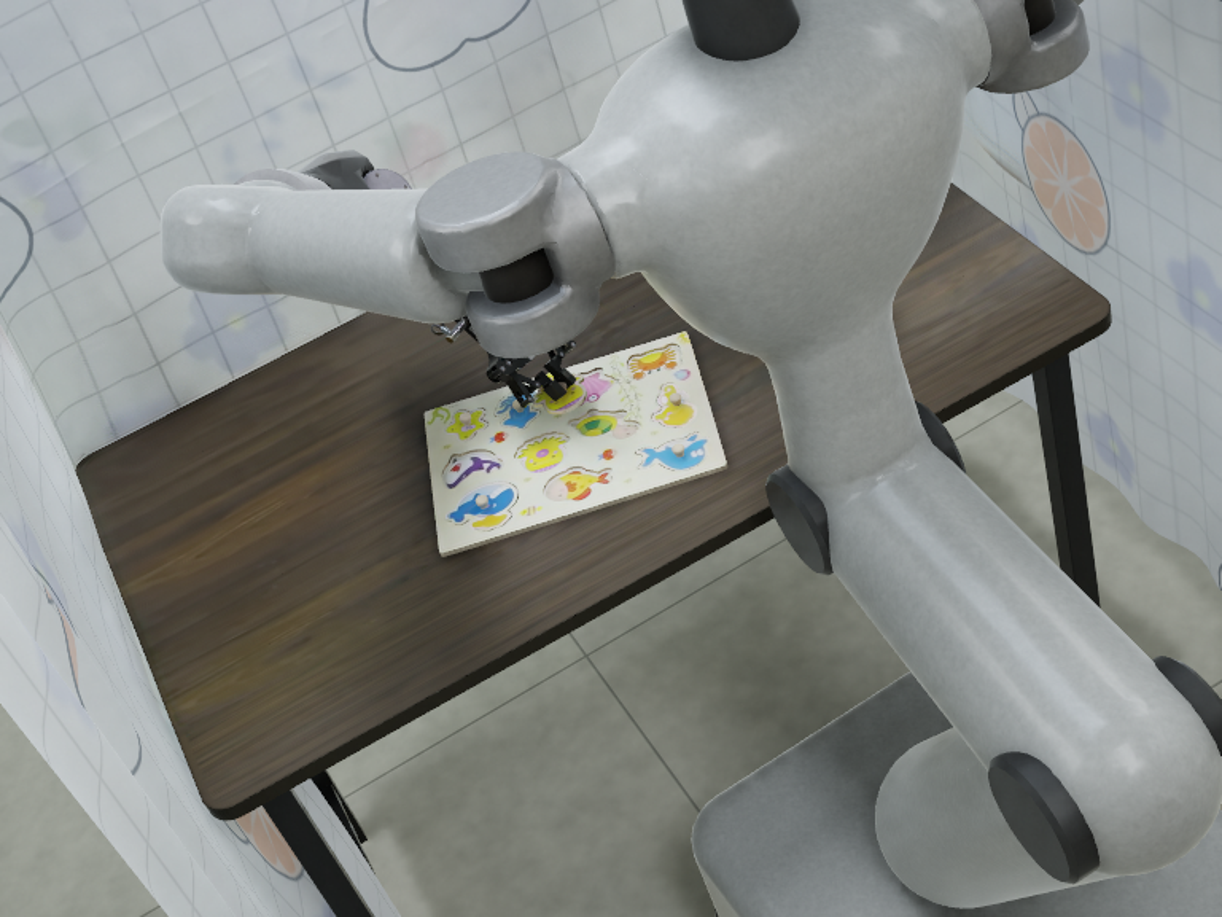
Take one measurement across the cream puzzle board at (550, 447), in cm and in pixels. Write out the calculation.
Real span ~ 29.9 cm
Edge pixels: (431, 485), (707, 399)
Span in the image = sqrt((707 - 431)**2 + (485 - 399)**2) = 289 px
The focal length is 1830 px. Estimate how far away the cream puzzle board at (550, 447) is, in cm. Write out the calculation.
Depth = focal length * real span / span in the image = 1830 * 29.9 / 289 = 189.3 cm
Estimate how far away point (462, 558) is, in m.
1.81
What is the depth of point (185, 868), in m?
1.25
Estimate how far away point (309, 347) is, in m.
2.13
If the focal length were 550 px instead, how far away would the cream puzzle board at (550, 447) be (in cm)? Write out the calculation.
Depth = focal length * real span / span in the image = 550 * 29.9 / 289 = 56.9 cm
